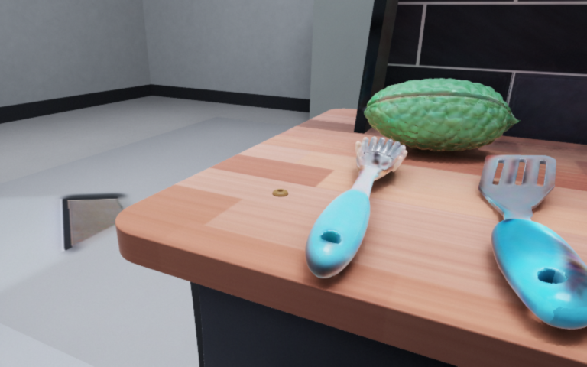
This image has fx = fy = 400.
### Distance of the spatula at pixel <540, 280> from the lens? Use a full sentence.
The spatula at pixel <540, 280> appears at a camera distance of 4.2 in.

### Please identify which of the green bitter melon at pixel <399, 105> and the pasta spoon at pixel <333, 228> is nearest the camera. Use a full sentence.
Of the green bitter melon at pixel <399, 105> and the pasta spoon at pixel <333, 228>, the camera is closer to the pasta spoon.

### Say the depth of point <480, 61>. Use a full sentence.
Point <480, 61> appears at a camera distance of 11.7 in.

